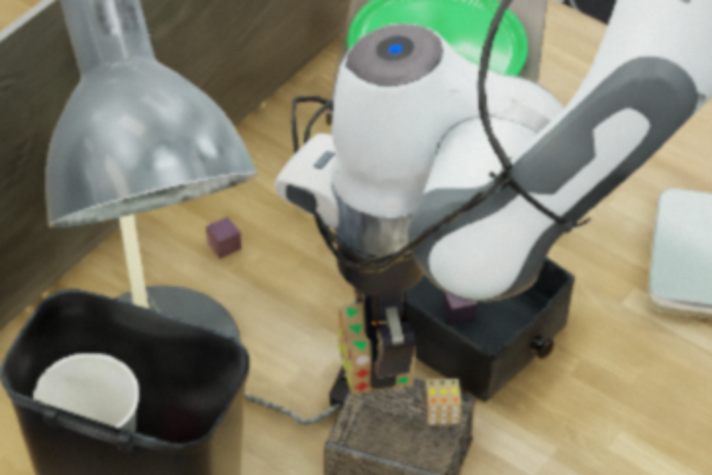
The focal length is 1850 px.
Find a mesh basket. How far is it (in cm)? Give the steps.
Pixel: (393, 446)
Endpoints: (335, 423), (464, 460)
Span in the image = sqrt((464 - 335)^2 + (460 - 423)^2) = 134 px
True span ≈ 12.4 cm
Depth = focal length * true span / span in the image = 1850 * 12.4 / 134 = 171.2 cm
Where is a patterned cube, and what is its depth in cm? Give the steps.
Pixel: (352, 316)
Endpoints: (345, 304), (365, 392)
Span in the image = sqrt((365 - 345)^2 + (392 - 304)^2) = 90 px
True span ≈ 7.8 cm
Depth = focal length * true span / span in the image = 1850 * 7.8 / 90 = 160.3 cm
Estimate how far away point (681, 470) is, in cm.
170.5
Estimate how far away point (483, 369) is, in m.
1.71
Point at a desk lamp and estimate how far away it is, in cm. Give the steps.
Pixel: (189, 152)
Endpoints: (49, 146), (254, 165)
Span in the image = sqrt((254 - 49)^2 + (165 - 146)^2) = 206 px
True span ≈ 14.3 cm
Depth = focal length * true span / span in the image = 1850 * 14.3 / 206 = 128.4 cm
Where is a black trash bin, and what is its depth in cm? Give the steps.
Pixel: (173, 360)
Endpoints: (0, 371), (243, 452)
Span in the image = sqrt((243 - 0)^2 + (452 - 371)^2) = 256 px
True span ≈ 21.6 cm
Depth = focal length * true span / span in the image = 1850 * 21.6 / 256 = 156.1 cm
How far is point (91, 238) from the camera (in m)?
1.82
